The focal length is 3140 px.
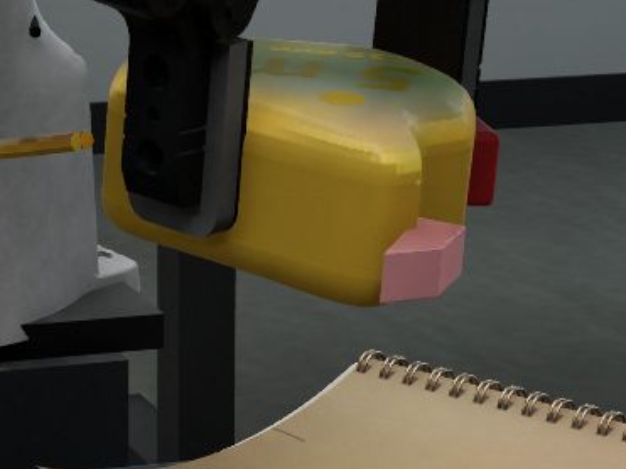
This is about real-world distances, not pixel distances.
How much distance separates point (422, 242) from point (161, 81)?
0.186ft

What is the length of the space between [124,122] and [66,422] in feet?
1.48

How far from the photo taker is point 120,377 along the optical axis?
3.362ft

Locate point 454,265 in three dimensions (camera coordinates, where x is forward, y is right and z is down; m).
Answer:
(0.575, 0.026, 0.006)

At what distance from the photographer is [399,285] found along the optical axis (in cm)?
56.2

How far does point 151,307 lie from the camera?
3.421ft

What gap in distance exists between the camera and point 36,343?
1022mm

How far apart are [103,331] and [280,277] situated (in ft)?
1.48

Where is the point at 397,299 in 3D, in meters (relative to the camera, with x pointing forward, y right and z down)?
(0.563, 0.015, 0.012)

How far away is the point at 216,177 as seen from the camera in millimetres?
578

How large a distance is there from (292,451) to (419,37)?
0.27 m

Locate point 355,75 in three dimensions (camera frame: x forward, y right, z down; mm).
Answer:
(609, 8, -31)

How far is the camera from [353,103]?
0.59 m

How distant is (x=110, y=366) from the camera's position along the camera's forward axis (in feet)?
3.35

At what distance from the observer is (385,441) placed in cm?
88.7

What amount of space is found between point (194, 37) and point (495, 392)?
34.9cm

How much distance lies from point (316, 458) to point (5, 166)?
0.623 ft

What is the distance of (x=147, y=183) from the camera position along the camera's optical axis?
1.906 ft
